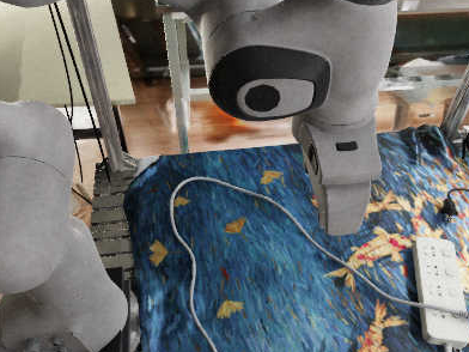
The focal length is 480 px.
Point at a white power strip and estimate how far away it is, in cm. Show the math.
Position in the image: (432, 253)
Edges: (415, 277), (459, 272)
Size in pixels = √((459 - 415)² + (277 - 272)²) = 44 px
Actual size ≈ 8.0 cm
Depth = focal length · actual size / size in pixels = 480 · 8.0 / 44 = 87.3 cm
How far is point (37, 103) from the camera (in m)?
0.598
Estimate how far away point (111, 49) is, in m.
1.593
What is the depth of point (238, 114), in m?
0.449
